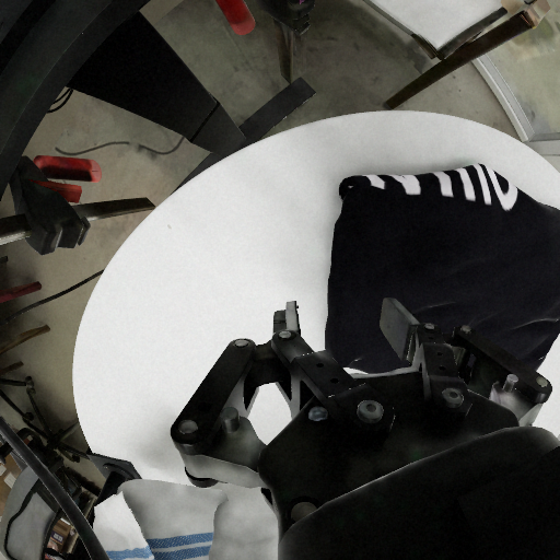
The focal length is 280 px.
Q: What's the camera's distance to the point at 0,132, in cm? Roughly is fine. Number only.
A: 7
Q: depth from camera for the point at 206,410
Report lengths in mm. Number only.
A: 75
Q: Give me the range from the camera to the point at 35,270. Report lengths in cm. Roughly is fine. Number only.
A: 94
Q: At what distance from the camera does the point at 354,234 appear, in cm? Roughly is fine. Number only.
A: 18
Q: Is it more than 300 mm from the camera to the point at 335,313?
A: No.
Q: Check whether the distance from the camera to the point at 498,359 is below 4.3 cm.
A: No.
